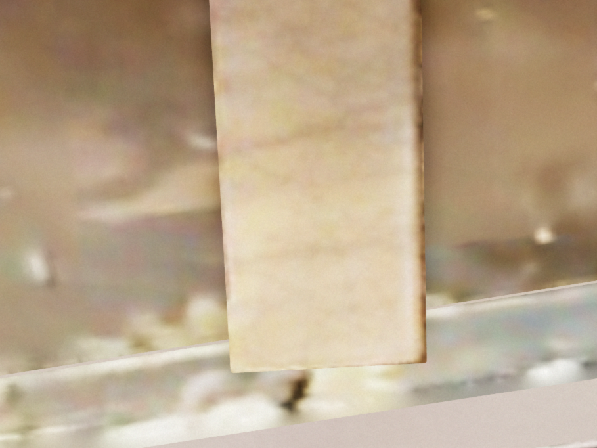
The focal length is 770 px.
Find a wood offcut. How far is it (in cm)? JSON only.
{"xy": [310, 96], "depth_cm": 19.6}
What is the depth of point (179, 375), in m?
0.242
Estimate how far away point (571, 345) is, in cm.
23.6
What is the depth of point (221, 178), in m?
0.202
